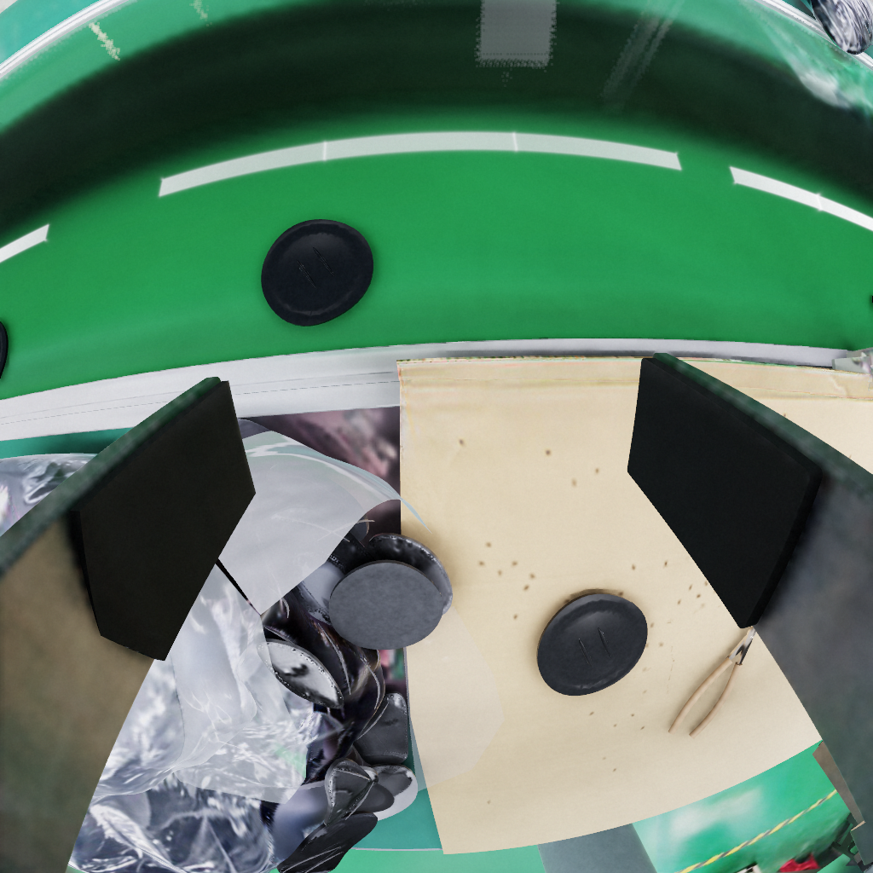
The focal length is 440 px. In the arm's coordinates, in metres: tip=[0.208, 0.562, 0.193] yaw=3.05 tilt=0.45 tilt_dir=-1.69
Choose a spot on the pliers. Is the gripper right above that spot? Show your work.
Pliers: pixel (751, 634)
Where the gripper would land: (433, 436)
Offset right in the picture ~ 0.250 m
Offset up in the picture ~ -0.176 m
Picture right, in the arm's axes = (cos(yaw), sin(yaw)) = (cos(3.05), sin(3.05)) = (-0.996, 0.091)
Picture up, in the arm's axes = (-sin(yaw), cos(yaw)) = (-0.091, -0.996)
Move = offset right * picture right + offset up * picture up = 0.250 * (-0.996, 0.091) + (-0.176) * (-0.091, -0.996) = (-0.233, 0.198) m
Goal = tip + move = (0.208, 0.562) + (-0.233, 0.198) = (-0.025, 0.760) m
Distance to move = sqrt((-0.233)**2 + 0.198**2) = 0.306 m
Lined up (within 0.02 m)? 0.306 >= 0.02, so no
